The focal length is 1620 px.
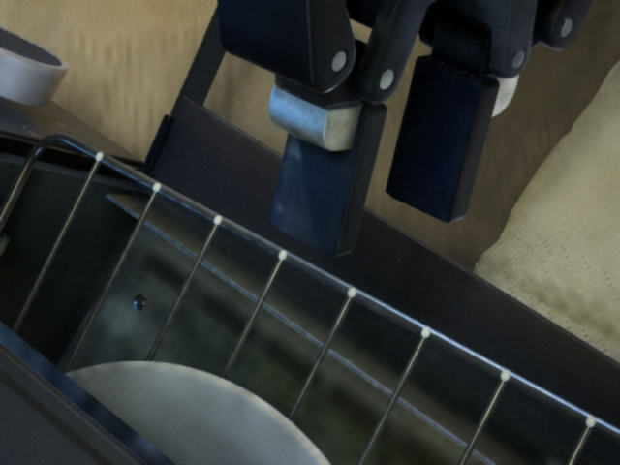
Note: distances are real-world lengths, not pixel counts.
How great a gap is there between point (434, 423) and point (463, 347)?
49 mm

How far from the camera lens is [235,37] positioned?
0.338 m

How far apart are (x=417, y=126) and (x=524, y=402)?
8.8 cm

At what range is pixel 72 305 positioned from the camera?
525 millimetres

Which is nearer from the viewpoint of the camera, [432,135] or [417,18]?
[417,18]

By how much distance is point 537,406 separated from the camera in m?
0.437

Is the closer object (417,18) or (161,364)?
(417,18)

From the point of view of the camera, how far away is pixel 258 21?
13.01 inches

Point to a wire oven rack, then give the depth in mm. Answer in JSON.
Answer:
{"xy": [162, 190], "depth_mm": 449}

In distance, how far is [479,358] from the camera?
0.386 m

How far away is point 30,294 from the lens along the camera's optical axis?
1.522 feet

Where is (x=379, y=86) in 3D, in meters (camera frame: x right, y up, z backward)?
(0.015, 0.031, -0.348)

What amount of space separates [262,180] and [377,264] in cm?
5.1

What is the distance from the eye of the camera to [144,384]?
415 millimetres

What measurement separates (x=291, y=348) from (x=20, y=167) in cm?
9.6

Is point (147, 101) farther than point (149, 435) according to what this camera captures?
Yes

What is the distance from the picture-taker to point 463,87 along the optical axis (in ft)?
1.278

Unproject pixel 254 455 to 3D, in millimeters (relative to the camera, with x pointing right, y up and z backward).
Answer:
(-14, -55, -396)
